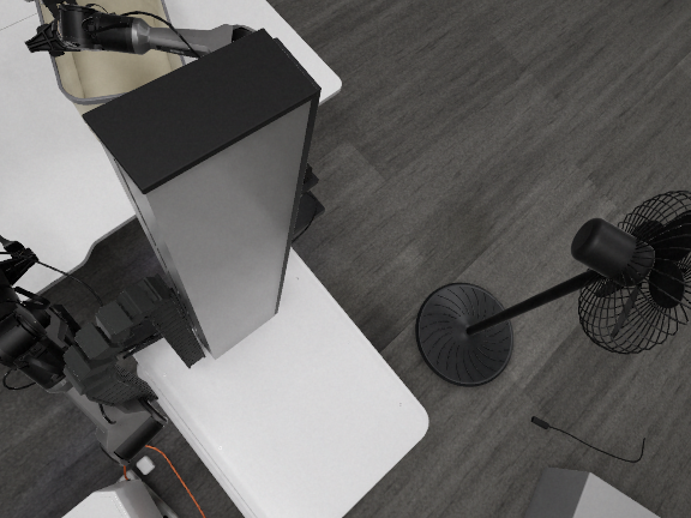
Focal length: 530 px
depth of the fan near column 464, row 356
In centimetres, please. Around 202 centimeters.
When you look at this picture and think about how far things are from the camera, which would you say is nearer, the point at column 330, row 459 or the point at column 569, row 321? The point at column 330, row 459.
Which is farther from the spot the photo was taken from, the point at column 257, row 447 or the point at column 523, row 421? The point at column 523, row 421 is the more distant one.
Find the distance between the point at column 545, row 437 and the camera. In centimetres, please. 202 centimeters or so.
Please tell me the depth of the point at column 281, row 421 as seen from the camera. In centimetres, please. Maybe 132 centimeters.
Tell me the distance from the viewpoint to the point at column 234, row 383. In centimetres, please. Estimated at 133 centimeters.
